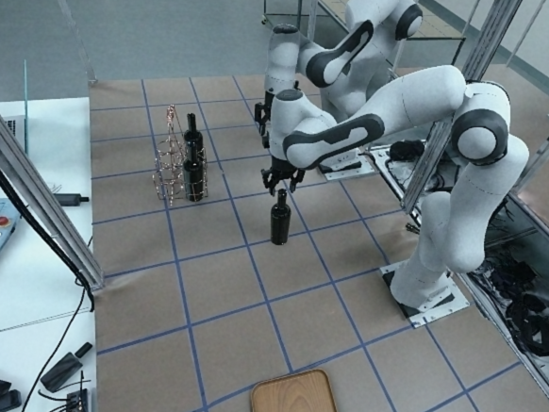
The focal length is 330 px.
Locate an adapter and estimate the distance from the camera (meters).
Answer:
(64, 368), 1.017 meters

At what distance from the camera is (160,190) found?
1433 millimetres

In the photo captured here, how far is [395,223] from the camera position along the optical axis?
4.417 feet

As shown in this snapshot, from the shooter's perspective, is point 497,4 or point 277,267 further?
point 277,267

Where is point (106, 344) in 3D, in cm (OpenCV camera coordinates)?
(-45.1, 39.5, 101.1)

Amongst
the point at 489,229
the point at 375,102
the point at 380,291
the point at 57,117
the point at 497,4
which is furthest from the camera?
the point at 489,229

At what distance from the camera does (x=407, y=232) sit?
4.318ft

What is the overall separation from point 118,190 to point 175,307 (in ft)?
1.884

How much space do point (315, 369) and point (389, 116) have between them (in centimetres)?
71.9

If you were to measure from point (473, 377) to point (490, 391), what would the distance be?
0.060 m

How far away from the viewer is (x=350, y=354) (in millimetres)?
975

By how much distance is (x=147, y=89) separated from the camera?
1.938 meters

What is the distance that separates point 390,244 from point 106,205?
1.083m

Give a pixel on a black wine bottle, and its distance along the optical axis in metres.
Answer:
(280, 210), 1.134 metres

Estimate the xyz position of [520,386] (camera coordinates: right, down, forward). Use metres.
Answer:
(0.781, 0.572, 0.891)

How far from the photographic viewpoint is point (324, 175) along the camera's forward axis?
152.5cm

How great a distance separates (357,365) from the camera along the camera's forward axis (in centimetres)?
95.1

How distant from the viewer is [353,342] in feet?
3.278
